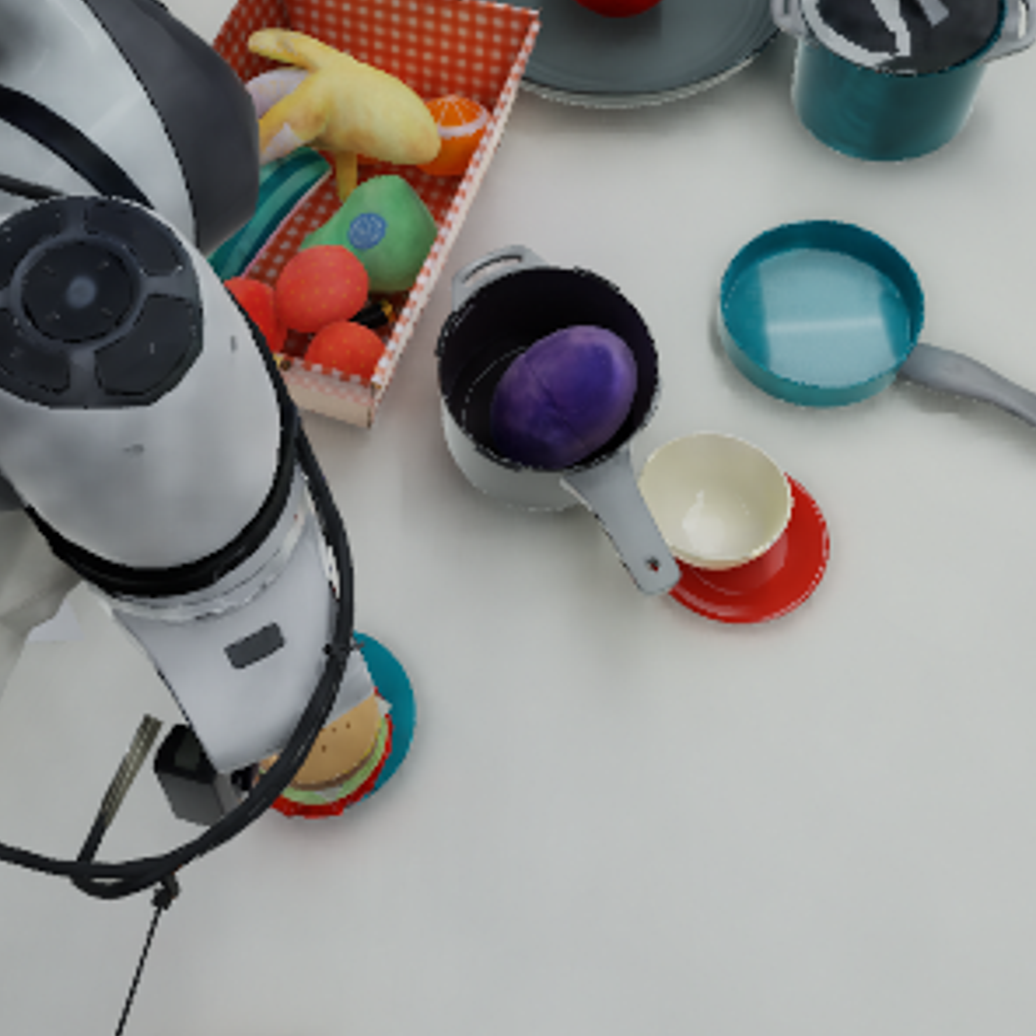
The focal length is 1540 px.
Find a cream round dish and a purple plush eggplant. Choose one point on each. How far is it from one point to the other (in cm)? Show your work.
Cream round dish: pixel (698, 502), depth ≈ 83.6 cm
Purple plush eggplant: pixel (596, 372), depth ≈ 79.7 cm
Gap in the image plane ≈ 9.1 cm
Depth gap = 83.6 − 79.7 = 3.9 cm
Distance = √(gap in the image plane² + depth gap²) = √(9.1² + 3.9²) = 9.9 cm
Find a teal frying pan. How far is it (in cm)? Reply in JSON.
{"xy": [827, 341], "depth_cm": 88.5}
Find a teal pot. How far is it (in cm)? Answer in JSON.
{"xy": [845, 103], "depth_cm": 90.9}
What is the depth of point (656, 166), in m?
0.959
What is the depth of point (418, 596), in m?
0.831
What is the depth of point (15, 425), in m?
0.437
